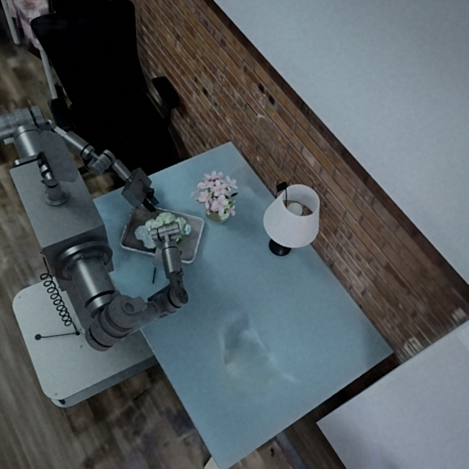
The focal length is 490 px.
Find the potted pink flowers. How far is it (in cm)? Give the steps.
Pixel: (218, 211)
Edges: (198, 183), (234, 207)
Span in the image = √((234 - 198)² + (207 - 183)²) = 43 px
Physical span ≈ 18.2 cm
Distance = focal length × physical span / span in the image = 490 × 18.2 / 43 = 207.4 cm
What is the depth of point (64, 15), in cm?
235.0
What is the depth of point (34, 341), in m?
2.111
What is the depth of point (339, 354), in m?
1.906
